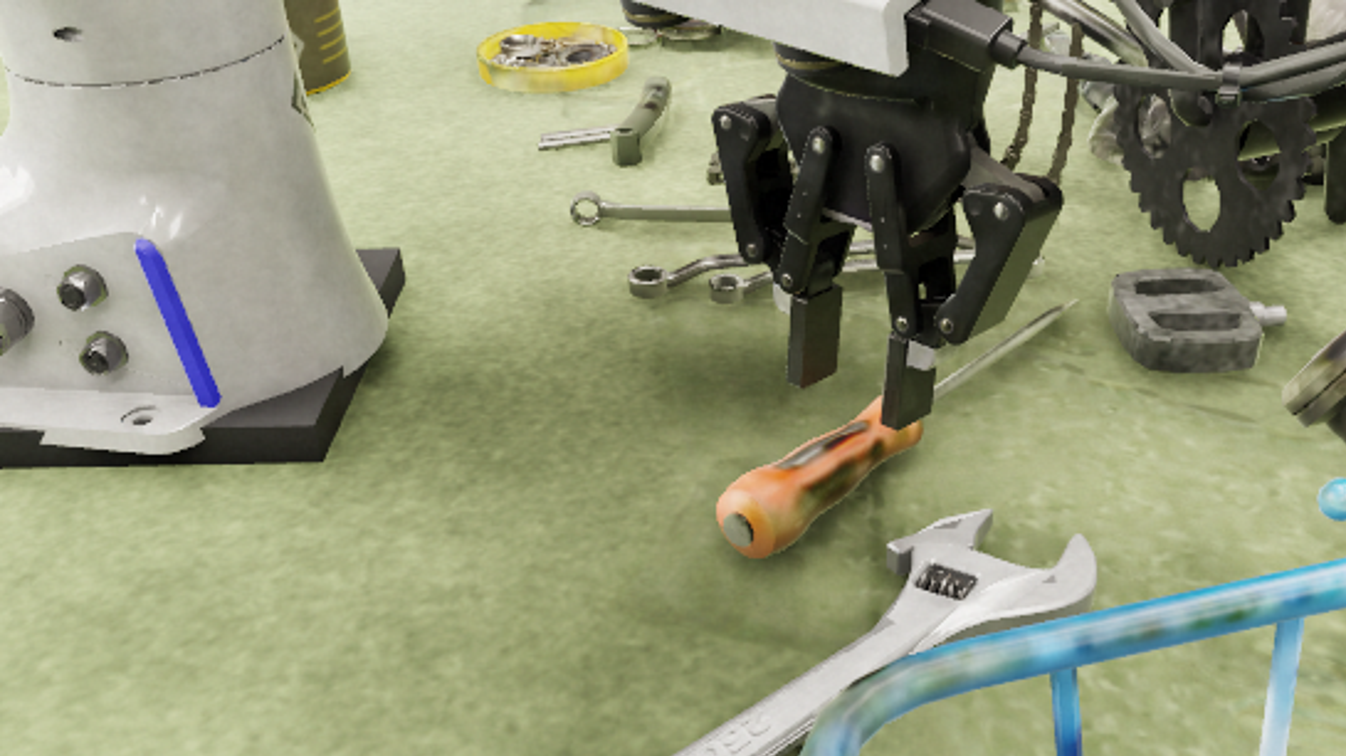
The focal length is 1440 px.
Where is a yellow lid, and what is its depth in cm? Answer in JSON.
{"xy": [579, 75], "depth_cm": 97.1}
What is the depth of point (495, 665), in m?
0.502
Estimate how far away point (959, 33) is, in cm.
36.4
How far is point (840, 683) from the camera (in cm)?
47.5
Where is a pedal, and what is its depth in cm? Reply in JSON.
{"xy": [1171, 324], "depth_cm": 67.0}
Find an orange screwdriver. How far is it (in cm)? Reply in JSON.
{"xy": [813, 475], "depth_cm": 54.9}
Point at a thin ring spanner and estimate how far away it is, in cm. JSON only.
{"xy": [591, 196], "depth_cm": 78.9}
